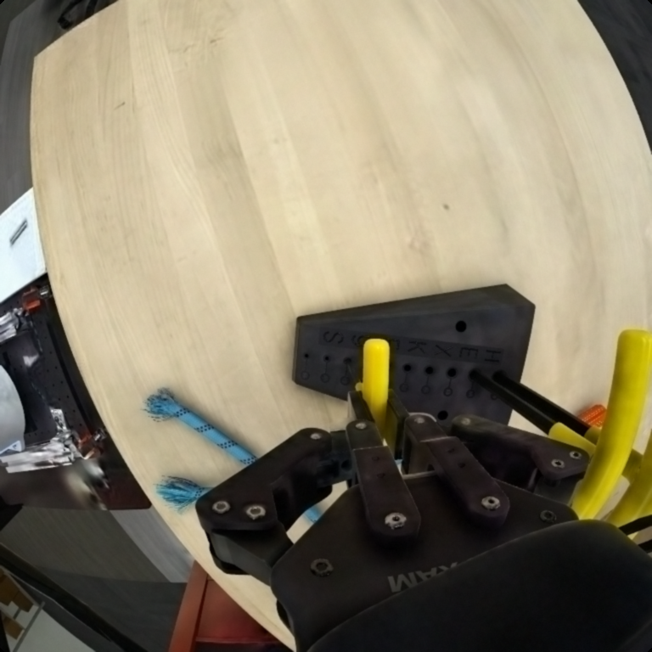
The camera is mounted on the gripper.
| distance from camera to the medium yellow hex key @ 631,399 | 3 inches |
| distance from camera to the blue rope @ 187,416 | 10 inches |
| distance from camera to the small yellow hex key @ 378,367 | 6 inches |
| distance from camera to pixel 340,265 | 10 inches |
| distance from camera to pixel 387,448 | 4 inches |
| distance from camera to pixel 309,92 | 9 inches |
